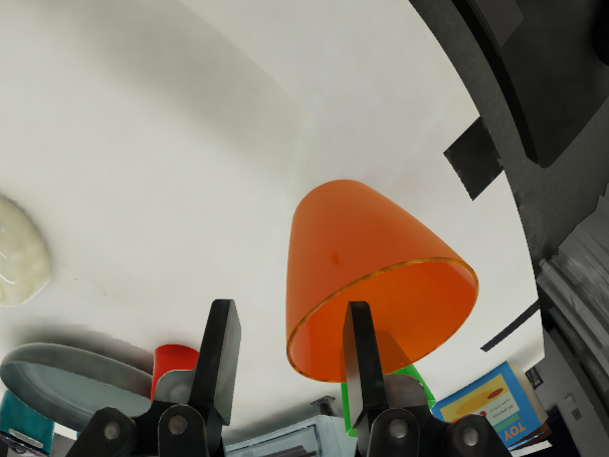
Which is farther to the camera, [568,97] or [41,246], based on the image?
[568,97]

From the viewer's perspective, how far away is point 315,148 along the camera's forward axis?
0.14 meters

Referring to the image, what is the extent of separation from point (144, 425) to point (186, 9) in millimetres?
146

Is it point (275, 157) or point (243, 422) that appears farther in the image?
point (243, 422)

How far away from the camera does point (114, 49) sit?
90 millimetres

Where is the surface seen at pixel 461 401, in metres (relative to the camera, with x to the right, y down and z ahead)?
(0.317, 0.344, 0.451)

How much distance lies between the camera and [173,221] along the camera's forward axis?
0.478 feet

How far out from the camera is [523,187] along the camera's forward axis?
1242 mm

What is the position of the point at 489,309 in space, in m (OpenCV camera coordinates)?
(0.214, 0.093, 0.279)

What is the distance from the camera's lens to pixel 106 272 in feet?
0.51

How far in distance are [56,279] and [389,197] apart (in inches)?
9.08

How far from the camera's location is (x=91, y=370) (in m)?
0.17

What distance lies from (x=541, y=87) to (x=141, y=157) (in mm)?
284

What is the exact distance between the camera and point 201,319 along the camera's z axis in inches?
7.70

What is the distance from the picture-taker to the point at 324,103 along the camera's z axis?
12.5cm

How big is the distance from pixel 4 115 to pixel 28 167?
0.03 metres

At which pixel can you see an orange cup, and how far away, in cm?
(380,267), 7.8 cm
